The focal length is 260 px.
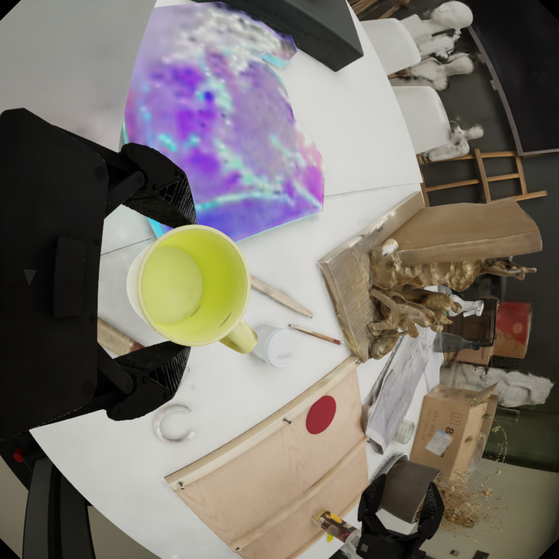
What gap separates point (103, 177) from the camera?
0.218ft

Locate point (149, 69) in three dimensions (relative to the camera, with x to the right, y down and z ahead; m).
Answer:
(-0.188, -0.303, 0.259)

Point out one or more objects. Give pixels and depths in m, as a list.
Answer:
- yellow green cup (194,268): 0.251 m
- grey pot (405,487): 0.598 m
- light wooden board (271,516): 0.418 m
- whitish open ring (160,414): 0.300 m
- gold sculpture (376,280): 0.534 m

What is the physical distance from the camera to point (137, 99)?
0.841ft

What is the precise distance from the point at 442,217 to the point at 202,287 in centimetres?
62.4

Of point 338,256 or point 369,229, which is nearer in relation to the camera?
point 338,256

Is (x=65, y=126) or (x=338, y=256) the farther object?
(x=338, y=256)

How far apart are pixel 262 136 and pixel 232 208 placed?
0.142 meters

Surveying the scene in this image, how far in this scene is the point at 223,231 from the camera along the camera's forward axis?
343mm

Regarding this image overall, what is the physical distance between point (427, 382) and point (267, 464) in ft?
2.586

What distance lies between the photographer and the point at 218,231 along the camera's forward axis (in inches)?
6.63

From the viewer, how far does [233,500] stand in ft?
1.202

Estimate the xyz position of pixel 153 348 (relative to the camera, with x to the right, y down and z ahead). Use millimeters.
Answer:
(-81, 44, 150)

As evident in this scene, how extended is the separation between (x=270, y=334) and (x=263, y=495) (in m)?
0.368

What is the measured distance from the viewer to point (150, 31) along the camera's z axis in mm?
246

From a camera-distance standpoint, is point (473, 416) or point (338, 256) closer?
point (338, 256)

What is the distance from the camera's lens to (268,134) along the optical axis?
15.25 inches

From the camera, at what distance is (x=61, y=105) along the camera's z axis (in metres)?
0.100
